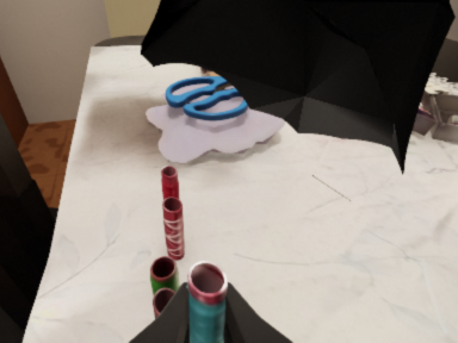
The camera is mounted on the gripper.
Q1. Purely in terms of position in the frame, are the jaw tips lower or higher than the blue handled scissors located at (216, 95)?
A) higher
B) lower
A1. B

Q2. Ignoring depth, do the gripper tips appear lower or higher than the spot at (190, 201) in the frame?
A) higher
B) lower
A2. B

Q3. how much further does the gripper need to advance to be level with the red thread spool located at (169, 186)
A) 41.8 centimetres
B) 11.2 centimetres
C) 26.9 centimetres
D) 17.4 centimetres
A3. B

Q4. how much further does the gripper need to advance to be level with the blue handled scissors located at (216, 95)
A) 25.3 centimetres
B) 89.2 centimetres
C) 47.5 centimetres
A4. A

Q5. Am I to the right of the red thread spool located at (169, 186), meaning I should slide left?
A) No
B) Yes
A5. B

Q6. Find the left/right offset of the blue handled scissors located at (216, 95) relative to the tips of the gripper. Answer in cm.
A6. 1.7 centimetres right.

